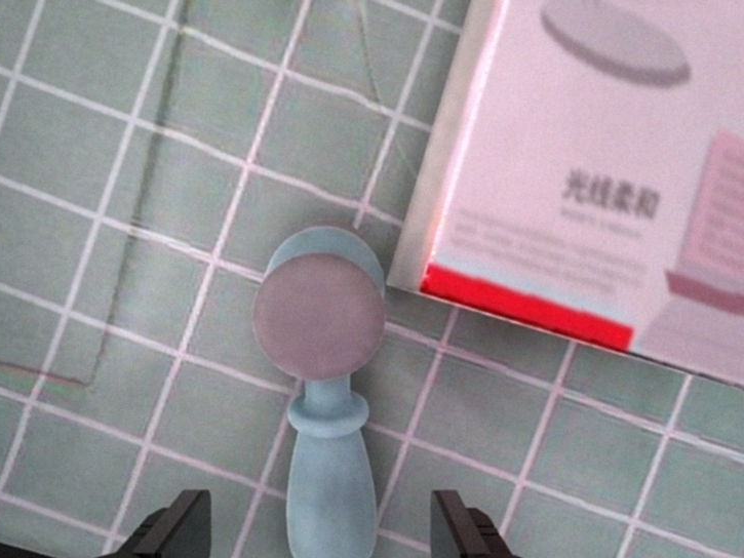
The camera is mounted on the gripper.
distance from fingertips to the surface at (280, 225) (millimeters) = 107
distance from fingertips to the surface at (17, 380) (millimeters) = 135
